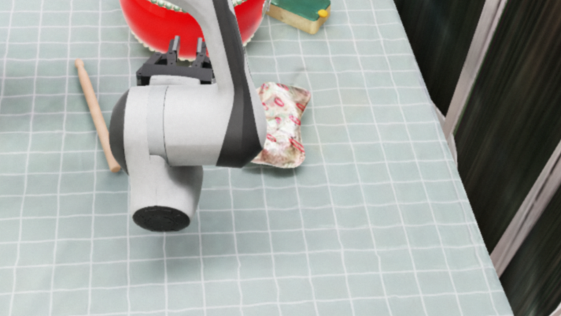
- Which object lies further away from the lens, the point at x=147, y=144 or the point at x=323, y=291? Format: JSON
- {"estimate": "point at x=323, y=291"}
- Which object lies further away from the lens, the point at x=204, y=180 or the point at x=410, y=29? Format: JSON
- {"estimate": "point at x=410, y=29"}
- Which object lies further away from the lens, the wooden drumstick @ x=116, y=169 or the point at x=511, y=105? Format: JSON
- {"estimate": "point at x=511, y=105"}
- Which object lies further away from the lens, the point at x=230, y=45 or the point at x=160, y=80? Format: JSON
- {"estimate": "point at x=160, y=80"}
